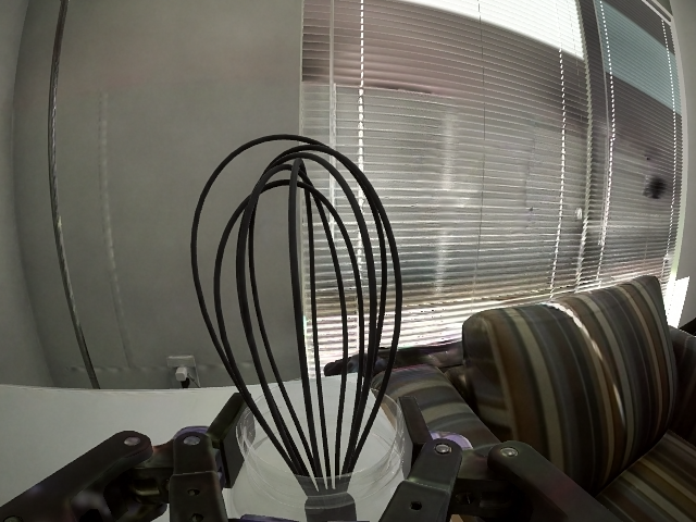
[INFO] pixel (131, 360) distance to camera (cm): 76
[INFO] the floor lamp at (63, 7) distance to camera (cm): 31
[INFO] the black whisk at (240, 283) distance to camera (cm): 9
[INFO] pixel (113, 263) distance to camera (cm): 70
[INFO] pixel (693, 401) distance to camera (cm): 47
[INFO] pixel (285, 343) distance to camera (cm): 86
